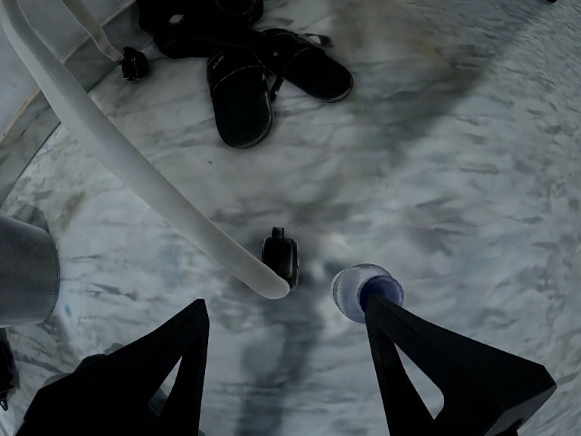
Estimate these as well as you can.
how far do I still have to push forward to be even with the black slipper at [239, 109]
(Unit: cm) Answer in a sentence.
The gripper's remaining advance to be level with the black slipper at [239, 109] is 42.9 cm.
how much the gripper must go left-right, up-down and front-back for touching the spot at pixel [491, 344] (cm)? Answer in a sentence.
Along the gripper's own axes, the spot at pixel [491, 344] is offset from the fingertips by 33.8 cm to the right, 25.8 cm down and 14.4 cm forward.
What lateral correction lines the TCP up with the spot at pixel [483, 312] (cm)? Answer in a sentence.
The left-right offset of the spot at pixel [483, 312] with respect to the end effector is 32.0 cm to the right.
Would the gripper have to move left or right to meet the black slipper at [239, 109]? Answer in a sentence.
In this image, the black slipper at [239, 109] sits on the gripper's left.
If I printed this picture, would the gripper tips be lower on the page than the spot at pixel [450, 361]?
No.
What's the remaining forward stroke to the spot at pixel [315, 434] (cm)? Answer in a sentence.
To be level with the spot at pixel [315, 434], the gripper must still advance 10.5 cm.
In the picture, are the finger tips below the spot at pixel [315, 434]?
No.
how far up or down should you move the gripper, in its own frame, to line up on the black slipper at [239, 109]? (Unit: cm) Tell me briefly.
Go 5.7 cm up.
